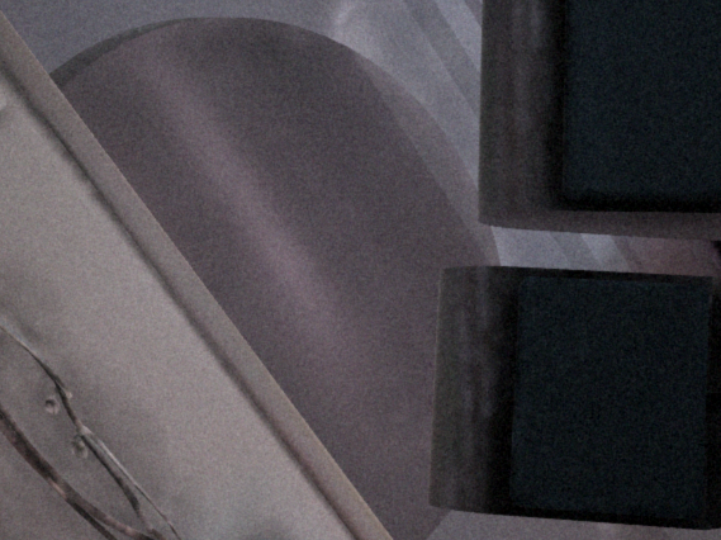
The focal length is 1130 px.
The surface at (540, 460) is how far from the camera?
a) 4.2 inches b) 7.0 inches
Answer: a) 4.2 inches
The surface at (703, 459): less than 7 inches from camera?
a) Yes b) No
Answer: a) Yes
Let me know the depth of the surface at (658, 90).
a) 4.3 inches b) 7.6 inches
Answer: a) 4.3 inches
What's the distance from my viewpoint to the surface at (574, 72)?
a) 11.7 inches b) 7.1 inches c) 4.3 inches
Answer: c) 4.3 inches
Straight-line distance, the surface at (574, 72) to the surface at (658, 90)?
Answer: 0.3 inches
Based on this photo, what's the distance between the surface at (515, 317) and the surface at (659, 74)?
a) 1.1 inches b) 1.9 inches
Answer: a) 1.1 inches
